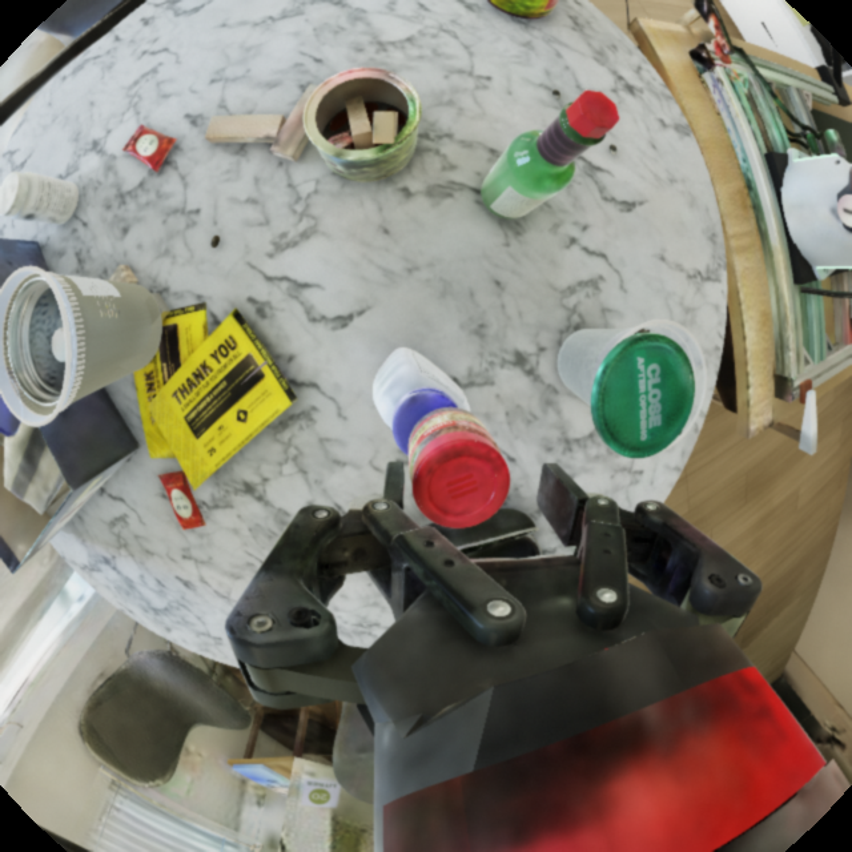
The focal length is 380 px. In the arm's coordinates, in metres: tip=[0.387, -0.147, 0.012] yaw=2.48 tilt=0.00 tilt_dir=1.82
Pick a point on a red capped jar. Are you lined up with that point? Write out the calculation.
Red capped jar: pixel (438, 426)
Where the gripper would land: (458, 443)
Error right in the picture ≈ -0.015 m
Error up in the picture ≈ 0.020 m
Picture right, in the arm's axes = (cos(yaw), sin(yaw)) = (cos(2.48), sin(2.48)) = (-0.789, 0.614)
Picture up, in the arm's axes = (-sin(yaw), cos(yaw)) = (-0.614, -0.789)
Move = error right × picture right + error up × picture up = -0.015 × (-0.789, 0.614) + 0.020 × (-0.614, -0.789) = (0.000, -0.025) m
Target = tip + move = (0.387, -0.147) + (0.000, -0.025) = (0.387, -0.172) m
Distance to move = √(0.000² + (-0.025)²) = 0.025 m
Lined up (within 0.02 m)? 0.025 ≥ 0.02, so no
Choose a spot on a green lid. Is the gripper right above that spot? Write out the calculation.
Green lid: pixel (639, 378)
Where the gripper would land: (458, 443)
Error right in the picture ≈ 0.118 m
Error up in the picture ≈ 0.042 m
Picture right, in the arm's axes = (cos(yaw), sin(yaw)) = (cos(2.48), sin(2.48)) = (-0.789, 0.614)
Picture up, in the arm's axes = (-sin(yaw), cos(yaw)) = (-0.614, -0.789)
Move = error right × picture right + error up × picture up = 0.118 × (-0.789, 0.614) + 0.042 × (-0.614, -0.789) = (-0.119, 0.039) m
Target = tip + move = (0.387, -0.147) + (-0.119, 0.039) = (0.268, -0.108) m
Distance to move = √((-0.119)² + 0.039²) = 0.125 m
Lined up (within 0.02 m)? 0.125 ≥ 0.02, so no
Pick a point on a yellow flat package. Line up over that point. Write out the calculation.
Yellow flat package: pixel (208, 425)
Where the gripper would land: (458, 443)
Error right in the picture ≈ -0.216 m
Error up in the picture ≈ -0.033 m (as if seen from straight overhead; perspective puts the point's pixel above the landing spot)
Picture right, in the arm's axes = (cos(yaw), sin(yaw)) = (cos(2.48), sin(2.48)) = (-0.789, 0.614)
Picture up, in the arm's axes = (-sin(yaw), cos(yaw)) = (-0.614, -0.789)
Move = error right × picture right + error up × picture up = -0.216 × (-0.789, 0.614) + (-0.033) × (-0.614, -0.789) = (0.191, -0.107) m
Target = tip + move = (0.387, -0.147) + (0.191, -0.107) = (0.578, -0.254) m
Distance to move = √(0.191² + (-0.107)²) = 0.219 m
Lined up to begin with (within 0.02 m)? 0.219 ≥ 0.02, so no
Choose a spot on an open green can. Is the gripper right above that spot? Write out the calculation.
Open green can: pixel (318, 111)
Where the gripper would land: (458, 443)
Error right in the picture ≈ -0.111 m
Error up in the picture ≈ 0.245 m
Picture right, in the arm's axes = (cos(yaw), sin(yaw)) = (cos(2.48), sin(2.48)) = (-0.789, 0.614)
Picture up, in the arm's axes = (-sin(yaw), cos(yaw)) = (-0.614, -0.789)
Move = error right × picture right + error up × picture up = -0.111 × (-0.789, 0.614) + 0.245 × (-0.614, -0.789) = (-0.063, -0.261) m
Target = tip + move = (0.387, -0.147) + (-0.063, -0.261) = (0.324, -0.408) m
Distance to move = √((-0.063)² + (-0.261)²) = 0.268 m
Lined up (within 0.02 m)? 0.268 ≥ 0.02, so no
